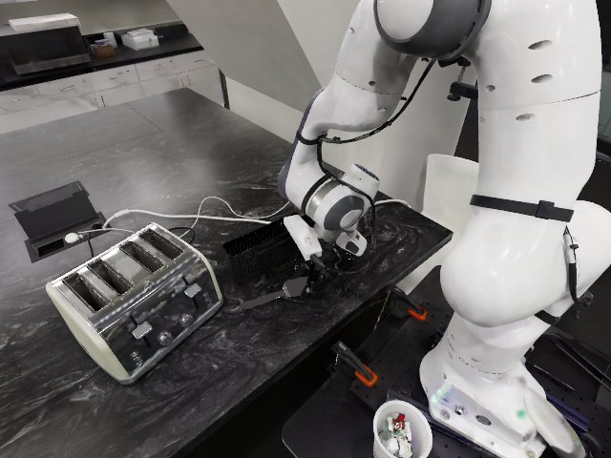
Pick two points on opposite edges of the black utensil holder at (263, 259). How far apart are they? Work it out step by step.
Real size: about 13.7 cm
Opposite edges: (256, 229), (276, 274)
Apparent size = sqrt((276 - 256)^2 + (274 - 229)^2) = 49 px
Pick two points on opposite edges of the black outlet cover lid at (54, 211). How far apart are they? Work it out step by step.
Real size: about 7.4 cm
Opposite edges: (51, 204), (60, 226)
Apparent size = sqrt((60 - 51)^2 + (226 - 204)^2) = 24 px
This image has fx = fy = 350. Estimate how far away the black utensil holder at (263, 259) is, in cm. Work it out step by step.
Distance = focal length * real size / apparent size = 350 * 13.7 / 49 = 97.9 cm
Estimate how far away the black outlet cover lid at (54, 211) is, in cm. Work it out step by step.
Distance = focal length * real size / apparent size = 350 * 7.4 / 24 = 107.9 cm
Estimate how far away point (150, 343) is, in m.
0.71
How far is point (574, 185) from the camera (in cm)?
35.2
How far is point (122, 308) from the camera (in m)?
0.66
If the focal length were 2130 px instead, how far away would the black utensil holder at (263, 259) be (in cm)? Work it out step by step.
Distance = focal length * real size / apparent size = 2130 * 13.7 / 49 = 595.5 cm
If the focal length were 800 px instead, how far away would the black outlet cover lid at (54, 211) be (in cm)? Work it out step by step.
Distance = focal length * real size / apparent size = 800 * 7.4 / 24 = 246.7 cm
